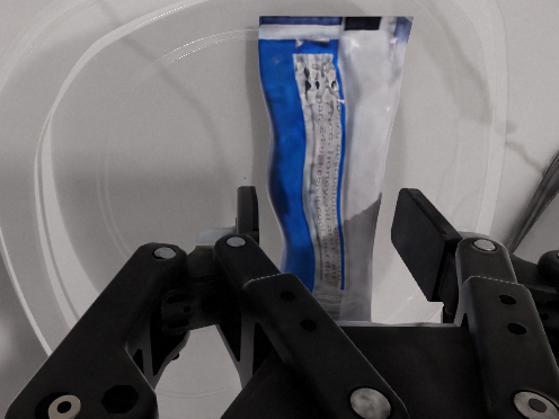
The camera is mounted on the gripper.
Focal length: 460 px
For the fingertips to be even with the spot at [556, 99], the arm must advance 8 cm.
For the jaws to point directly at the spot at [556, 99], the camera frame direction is up.
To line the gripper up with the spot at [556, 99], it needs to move 13 cm to the right.
